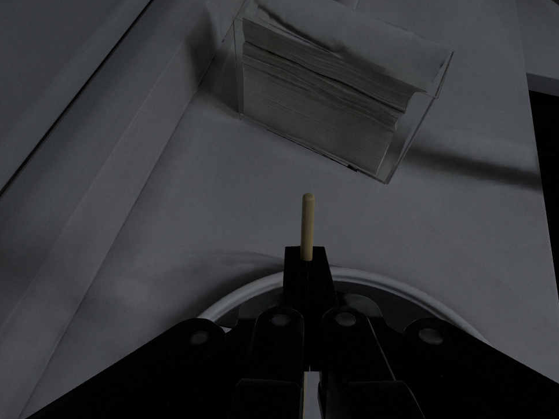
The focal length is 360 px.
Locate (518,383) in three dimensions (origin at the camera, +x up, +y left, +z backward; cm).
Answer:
(-3.3, -4.5, -6.7)

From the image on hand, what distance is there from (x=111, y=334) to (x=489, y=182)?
572 mm

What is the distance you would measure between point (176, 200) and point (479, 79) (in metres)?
0.60

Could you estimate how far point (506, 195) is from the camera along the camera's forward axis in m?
0.54

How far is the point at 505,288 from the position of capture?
470 millimetres

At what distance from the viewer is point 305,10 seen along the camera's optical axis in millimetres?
447

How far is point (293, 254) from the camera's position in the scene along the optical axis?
120 mm

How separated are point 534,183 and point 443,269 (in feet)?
0.76

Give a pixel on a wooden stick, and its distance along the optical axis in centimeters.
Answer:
(308, 252), 11.4 centimeters

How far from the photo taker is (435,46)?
16.77 inches

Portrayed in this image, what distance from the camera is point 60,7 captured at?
1.309ft

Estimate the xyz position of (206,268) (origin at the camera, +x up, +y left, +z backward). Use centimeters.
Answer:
(-7.6, 9.4, -46.5)

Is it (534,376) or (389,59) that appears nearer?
(534,376)

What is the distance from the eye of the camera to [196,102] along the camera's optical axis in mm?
608

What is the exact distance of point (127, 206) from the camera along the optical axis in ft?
1.60

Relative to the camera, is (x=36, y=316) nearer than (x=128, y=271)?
Yes

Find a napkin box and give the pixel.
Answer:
[402, 104]

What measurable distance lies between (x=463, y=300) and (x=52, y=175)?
51.8cm

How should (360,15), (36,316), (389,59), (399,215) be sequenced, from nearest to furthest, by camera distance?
1. (36,316)
2. (389,59)
3. (360,15)
4. (399,215)
